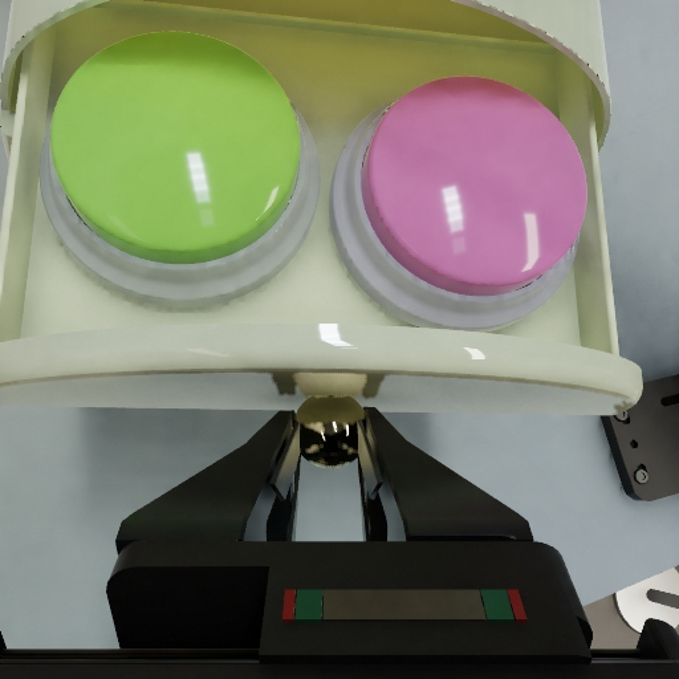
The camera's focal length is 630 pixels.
Check the photo: how much farther is the point at <113, 409> than the point at <162, 524> in cm?
approx. 25.9 centimetres

How far away from the viewer does the pink button at pixel <495, 203> sit in cm?
approx. 18.3 centimetres

Estimate how far from the lens the green button at pixel <185, 129> is. [cm]
approx. 17.3 centimetres

What depth would a depth sensor at the camera report for the point at <386, 260> in cm?
approx. 19.1 centimetres

